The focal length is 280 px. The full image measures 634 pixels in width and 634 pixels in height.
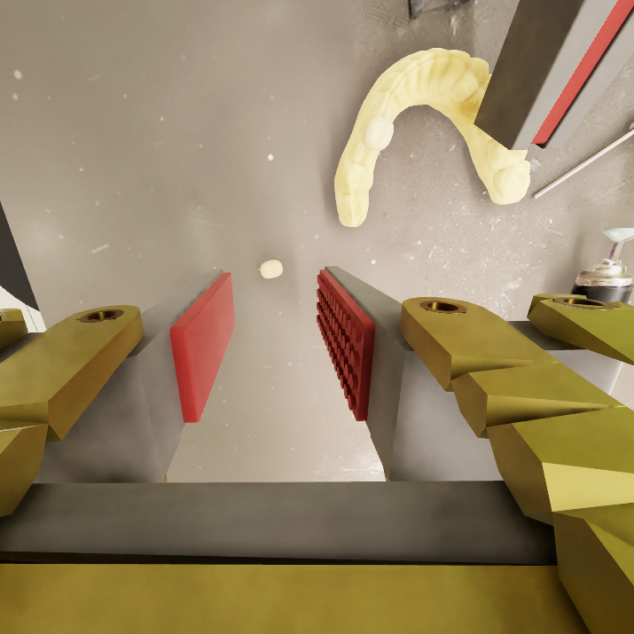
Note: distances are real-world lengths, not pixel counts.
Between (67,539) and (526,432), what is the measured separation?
2.9 centimetres

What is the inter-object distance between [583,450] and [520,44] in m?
0.11

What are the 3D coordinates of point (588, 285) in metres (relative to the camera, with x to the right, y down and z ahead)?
(0.103, -0.013, 0.137)

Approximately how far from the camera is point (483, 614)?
0.61 inches

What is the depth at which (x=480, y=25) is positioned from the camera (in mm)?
108

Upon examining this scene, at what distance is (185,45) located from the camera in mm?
91

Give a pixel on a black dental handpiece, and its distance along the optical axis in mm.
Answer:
(596, 280), 135 mm

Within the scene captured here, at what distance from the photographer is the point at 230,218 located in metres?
0.11

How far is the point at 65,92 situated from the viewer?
0.09 meters

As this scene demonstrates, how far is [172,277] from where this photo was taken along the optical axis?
0.385 ft

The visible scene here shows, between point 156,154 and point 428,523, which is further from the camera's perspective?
point 156,154

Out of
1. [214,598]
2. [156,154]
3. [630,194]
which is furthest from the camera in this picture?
[630,194]

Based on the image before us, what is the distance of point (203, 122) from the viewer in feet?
0.33

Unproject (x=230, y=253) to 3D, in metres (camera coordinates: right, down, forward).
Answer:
(-0.042, -0.029, 0.119)

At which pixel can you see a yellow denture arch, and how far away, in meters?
(401, 83), 0.095 meters

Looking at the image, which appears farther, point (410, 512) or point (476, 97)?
point (476, 97)

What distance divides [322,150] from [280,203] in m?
0.03

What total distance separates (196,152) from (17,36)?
0.235 feet

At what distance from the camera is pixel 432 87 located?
0.10 meters
